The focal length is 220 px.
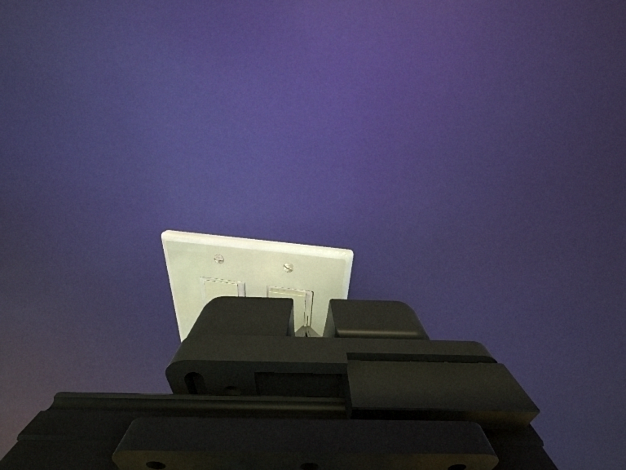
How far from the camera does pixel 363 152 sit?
119mm

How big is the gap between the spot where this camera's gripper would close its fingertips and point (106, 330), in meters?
0.177

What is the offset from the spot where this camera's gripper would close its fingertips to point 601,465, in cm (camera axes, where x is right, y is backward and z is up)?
(23.4, -2.2, -11.6)

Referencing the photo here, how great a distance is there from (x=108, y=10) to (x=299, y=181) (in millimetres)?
124

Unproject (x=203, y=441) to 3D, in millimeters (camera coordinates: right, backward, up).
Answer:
(-14, -28, -26)

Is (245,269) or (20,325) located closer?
(245,269)

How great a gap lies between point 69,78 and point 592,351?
1.156ft

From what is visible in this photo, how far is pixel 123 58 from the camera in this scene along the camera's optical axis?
0.385 ft

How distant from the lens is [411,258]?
0.137m

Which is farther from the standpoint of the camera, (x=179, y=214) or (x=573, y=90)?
(x=179, y=214)

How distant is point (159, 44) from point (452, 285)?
20.9 cm

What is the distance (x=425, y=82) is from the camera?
0.105 meters

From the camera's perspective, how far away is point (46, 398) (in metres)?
0.244

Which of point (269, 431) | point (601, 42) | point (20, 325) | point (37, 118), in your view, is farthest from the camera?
point (20, 325)

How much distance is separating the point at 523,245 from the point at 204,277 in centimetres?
19.5

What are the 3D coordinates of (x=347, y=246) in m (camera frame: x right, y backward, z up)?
(0.021, -0.139, -0.007)

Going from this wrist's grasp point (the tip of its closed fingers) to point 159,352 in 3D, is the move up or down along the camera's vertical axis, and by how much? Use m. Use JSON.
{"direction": "down", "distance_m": 0.036}

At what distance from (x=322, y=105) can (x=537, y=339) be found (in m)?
0.197

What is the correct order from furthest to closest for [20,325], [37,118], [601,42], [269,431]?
[20,325]
[37,118]
[601,42]
[269,431]

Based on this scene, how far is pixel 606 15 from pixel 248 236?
191mm

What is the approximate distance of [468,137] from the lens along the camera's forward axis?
0.111 meters

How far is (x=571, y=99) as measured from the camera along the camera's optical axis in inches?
3.97

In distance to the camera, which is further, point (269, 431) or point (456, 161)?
point (456, 161)

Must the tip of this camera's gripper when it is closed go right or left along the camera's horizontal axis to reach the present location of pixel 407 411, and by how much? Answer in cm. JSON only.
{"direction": "right", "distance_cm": 2.0}

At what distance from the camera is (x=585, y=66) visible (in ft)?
0.317

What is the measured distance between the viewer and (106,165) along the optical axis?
0.458 feet

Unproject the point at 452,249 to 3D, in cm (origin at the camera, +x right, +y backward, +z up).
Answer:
(8.2, -13.2, -0.8)
